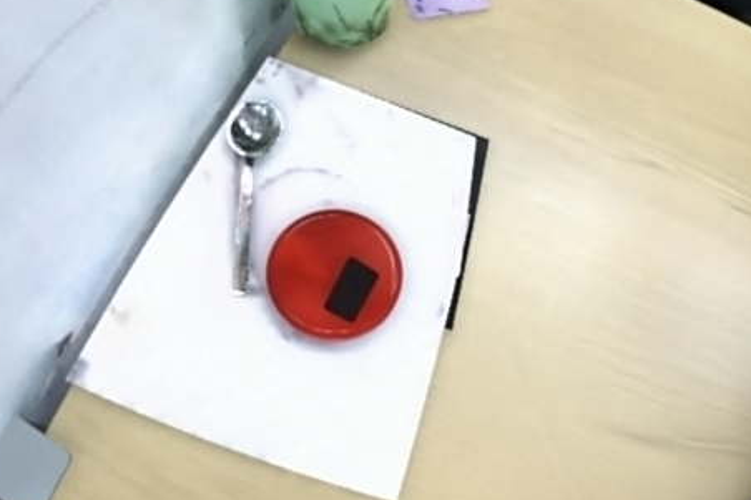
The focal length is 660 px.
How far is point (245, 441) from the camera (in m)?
0.390
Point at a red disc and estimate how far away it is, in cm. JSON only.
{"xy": [329, 271], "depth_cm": 42.9}
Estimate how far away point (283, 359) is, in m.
0.418
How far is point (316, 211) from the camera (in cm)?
45.1
